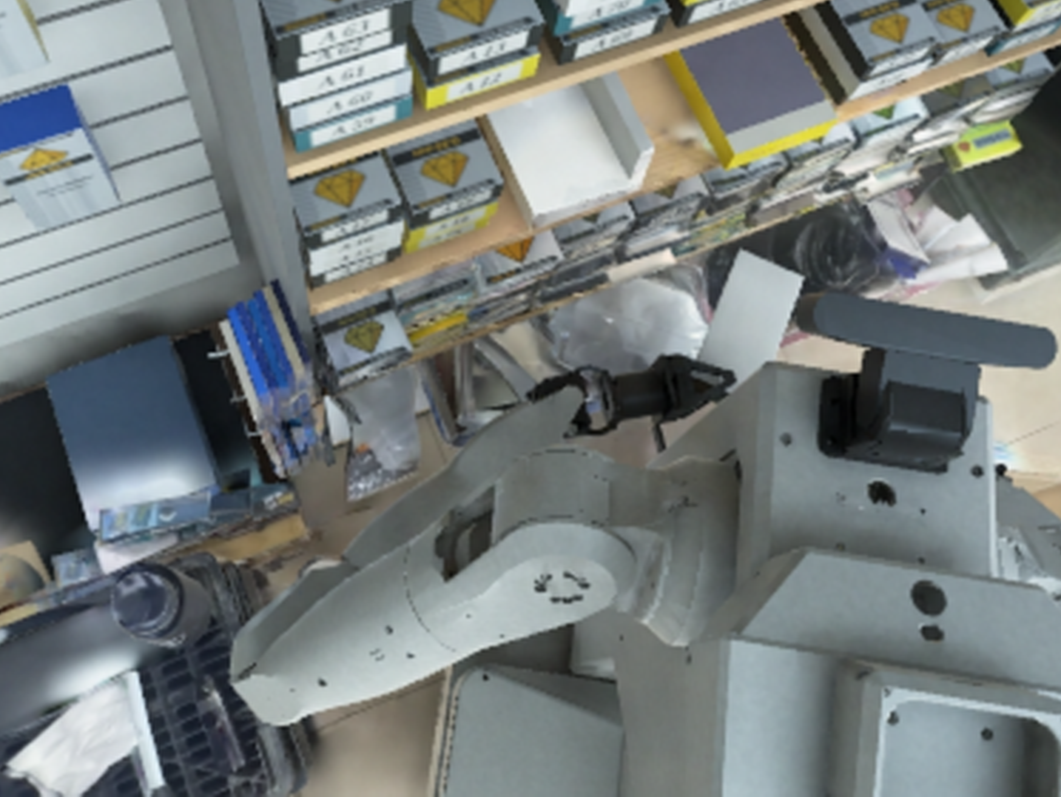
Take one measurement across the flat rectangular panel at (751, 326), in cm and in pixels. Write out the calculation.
True size ≈ 9.0 cm
Edges: (714, 312), (782, 339)
Size in pixels = √((782 − 714)² + (339 − 312)²) = 73 px
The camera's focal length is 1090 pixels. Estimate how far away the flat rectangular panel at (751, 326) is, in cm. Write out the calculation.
Depth = focal length × true size ÷ size in pixels = 1090 × 9.0 ÷ 73 = 134.4 cm
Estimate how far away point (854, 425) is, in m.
0.811
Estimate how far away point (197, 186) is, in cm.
142.1
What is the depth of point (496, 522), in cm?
90.1
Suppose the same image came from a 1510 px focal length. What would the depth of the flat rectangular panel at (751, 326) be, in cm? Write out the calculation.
Depth = focal length × true size ÷ size in pixels = 1510 × 9.0 ÷ 73 = 186.2 cm
